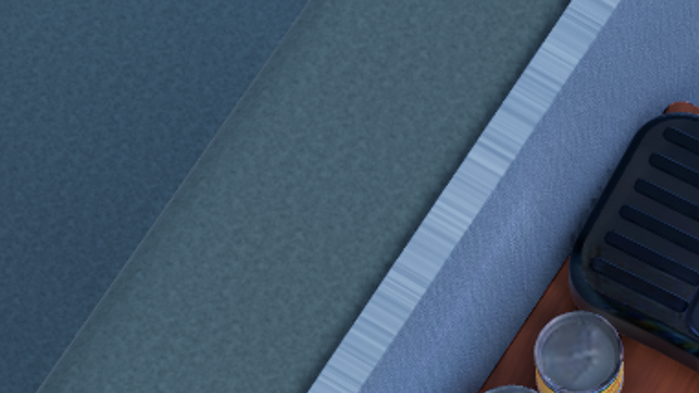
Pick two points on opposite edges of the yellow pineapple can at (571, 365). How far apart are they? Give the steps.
Physical span ≈ 6.4 cm
Endpoints: (535, 365), (621, 365)
Apparent span = 621 − 535 = 86 px
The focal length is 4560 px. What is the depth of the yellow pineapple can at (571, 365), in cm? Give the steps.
Depth = focal length × physical span ÷ apparent span = 4560 × 6.4 ÷ 86 = 339.3 cm
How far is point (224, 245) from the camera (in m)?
3.148
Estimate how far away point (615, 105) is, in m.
3.369
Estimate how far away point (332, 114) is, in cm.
318.3
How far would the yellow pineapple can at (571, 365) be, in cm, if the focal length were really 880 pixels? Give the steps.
Depth = focal length × physical span ÷ apparent span = 880 × 6.4 ÷ 86 = 65.5 cm
